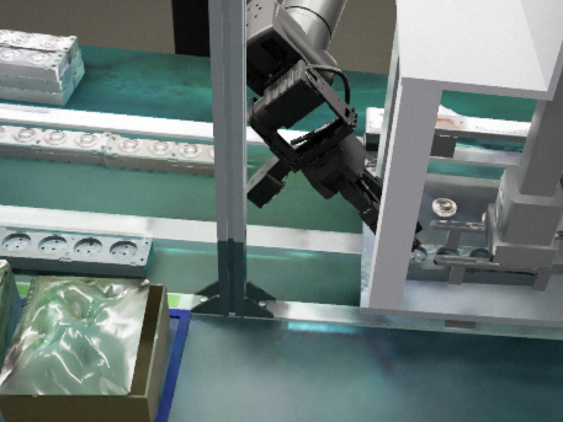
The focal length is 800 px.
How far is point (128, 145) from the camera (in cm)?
124.6
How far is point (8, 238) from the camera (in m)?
1.064
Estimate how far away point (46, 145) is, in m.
1.219
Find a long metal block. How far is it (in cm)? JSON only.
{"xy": [137, 158], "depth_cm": 122.5}
